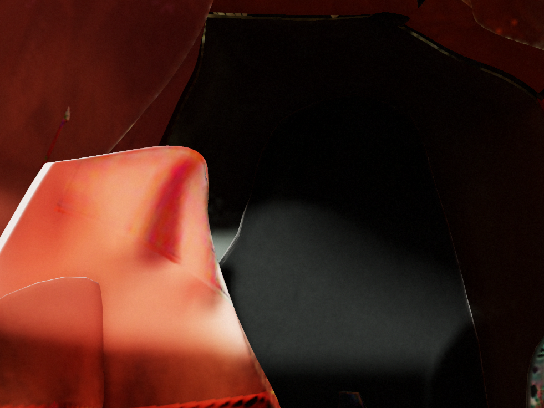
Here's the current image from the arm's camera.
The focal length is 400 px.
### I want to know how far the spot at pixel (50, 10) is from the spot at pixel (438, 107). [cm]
About 19.6 centimetres

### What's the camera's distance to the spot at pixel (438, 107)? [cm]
About 22.9 centimetres

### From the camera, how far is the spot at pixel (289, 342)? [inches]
About 6.7 inches

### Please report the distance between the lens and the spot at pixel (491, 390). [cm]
About 21.0 centimetres

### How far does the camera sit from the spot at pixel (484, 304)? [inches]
About 8.5 inches

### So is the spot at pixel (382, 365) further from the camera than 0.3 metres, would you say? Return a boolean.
False

